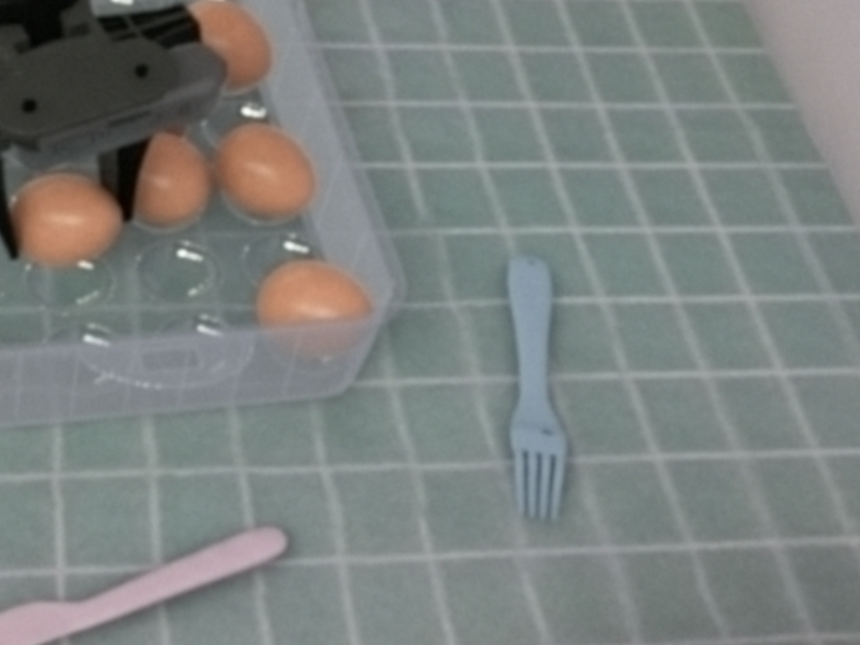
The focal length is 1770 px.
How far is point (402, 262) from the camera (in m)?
0.871
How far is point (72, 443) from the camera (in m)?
0.772
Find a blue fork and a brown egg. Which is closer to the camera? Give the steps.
Blue fork: pixel (527, 289), depth ≈ 85.9 cm
Brown egg: pixel (87, 221), depth ≈ 77.4 cm
Comparison: 77.4 < 85.9
Closer to the camera: brown egg
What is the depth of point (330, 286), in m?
0.779
